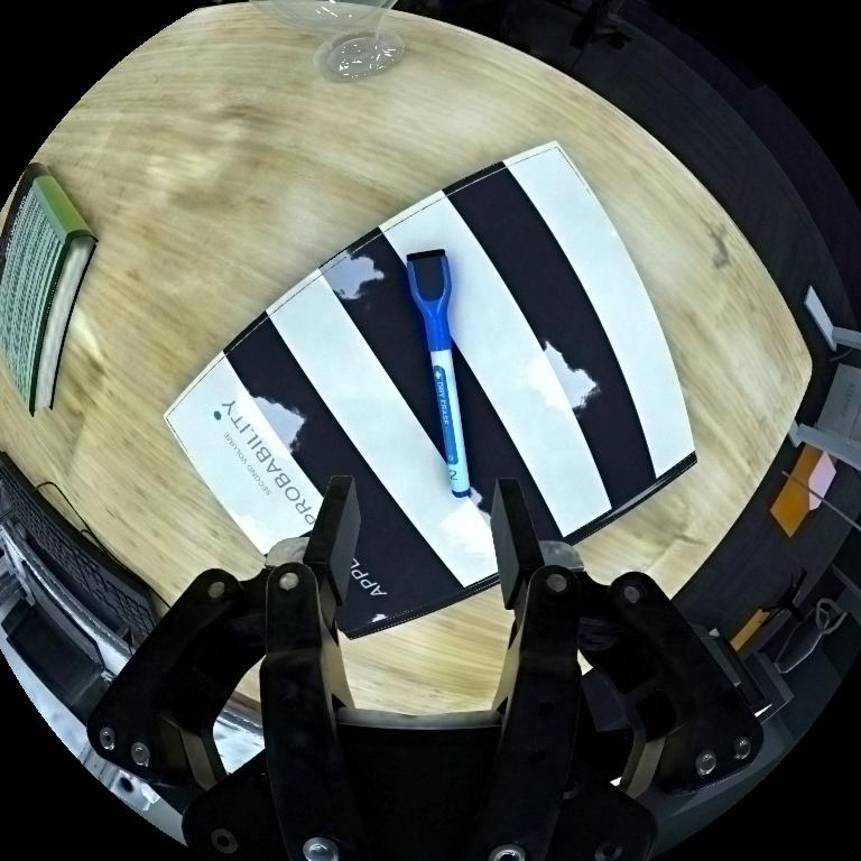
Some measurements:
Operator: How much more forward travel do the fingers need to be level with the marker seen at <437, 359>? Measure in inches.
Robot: 2.2 in
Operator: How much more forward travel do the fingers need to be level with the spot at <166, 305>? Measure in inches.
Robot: 4.0 in
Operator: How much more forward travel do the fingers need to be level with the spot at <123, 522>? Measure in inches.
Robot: 2.5 in
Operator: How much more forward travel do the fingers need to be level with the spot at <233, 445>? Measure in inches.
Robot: 2.3 in
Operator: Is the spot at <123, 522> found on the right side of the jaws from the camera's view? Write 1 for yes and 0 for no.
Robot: 0
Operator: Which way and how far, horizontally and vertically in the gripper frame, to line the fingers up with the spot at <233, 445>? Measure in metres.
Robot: 0.114 m left, 0.019 m down
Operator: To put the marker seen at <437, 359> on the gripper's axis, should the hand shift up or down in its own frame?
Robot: up
